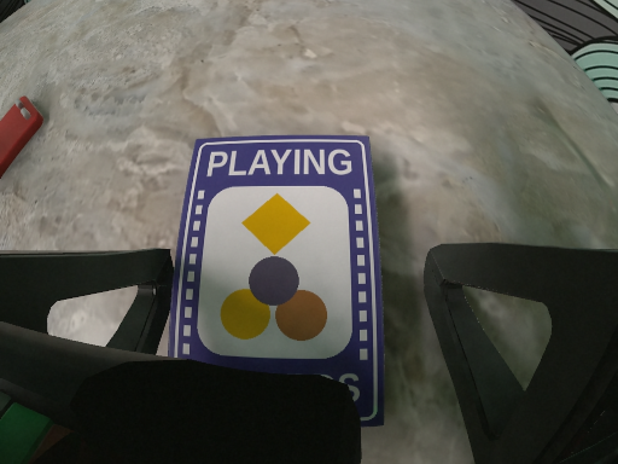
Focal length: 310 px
From the look of it, the spot at <437, 442> is 8.5cm from the camera.
The spot at <606, 190> appears at a camera distance of 11.9cm.
A straight line from the spot at <579, 22> to the spot at <437, 442> would be 31.9cm long.
The spot at <325, 34> is at a depth of 15.1cm.
The camera sees the spot at <554, 120> at a depth of 13.4cm.
